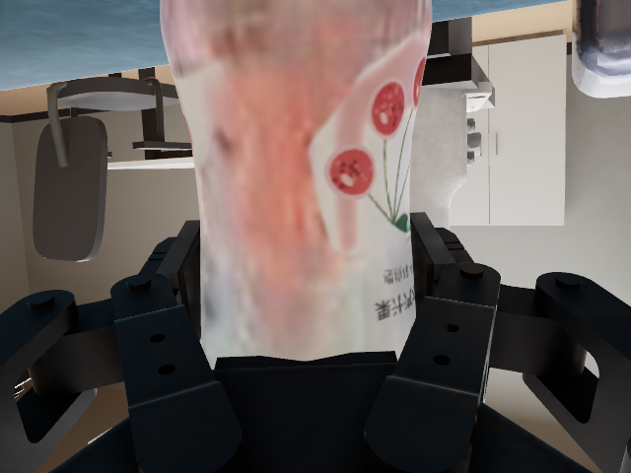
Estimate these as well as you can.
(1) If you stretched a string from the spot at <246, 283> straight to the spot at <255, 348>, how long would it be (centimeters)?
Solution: Close to 1.5 cm.
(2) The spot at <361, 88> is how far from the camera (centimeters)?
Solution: Looks like 11.4 cm.
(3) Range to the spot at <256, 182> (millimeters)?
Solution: The camera is 117 mm from the spot at <256, 182>.
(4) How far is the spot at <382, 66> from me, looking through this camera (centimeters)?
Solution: 11.5 cm from the camera.
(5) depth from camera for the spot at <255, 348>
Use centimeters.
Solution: Approximately 12.1 cm.
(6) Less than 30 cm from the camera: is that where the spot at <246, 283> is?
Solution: Yes.
